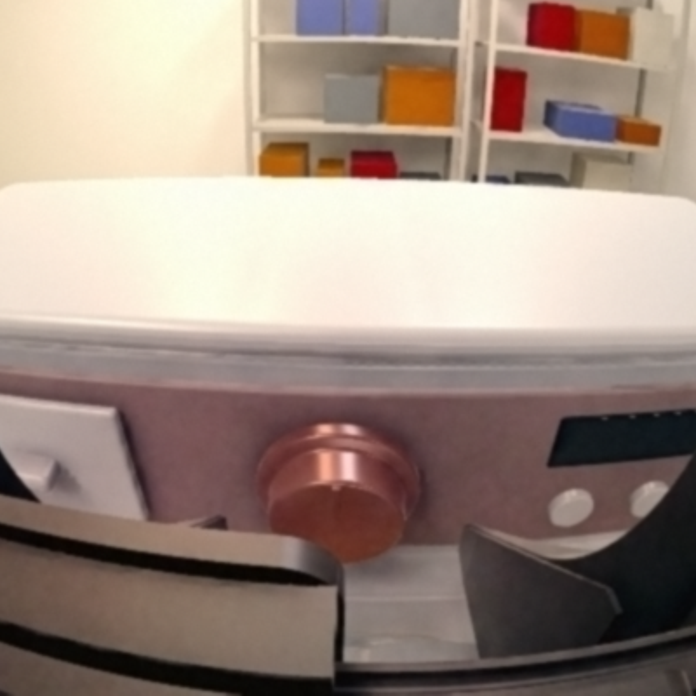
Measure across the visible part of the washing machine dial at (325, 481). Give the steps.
True size ~ 4.4 cm
Edges: (262, 455), (407, 517)
Size in the image = sqrt((407 - 262)**2 + (517 - 455)**2) = 158 px
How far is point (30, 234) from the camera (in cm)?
19.8
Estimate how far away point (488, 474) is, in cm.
16.1
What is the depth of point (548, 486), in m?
0.164
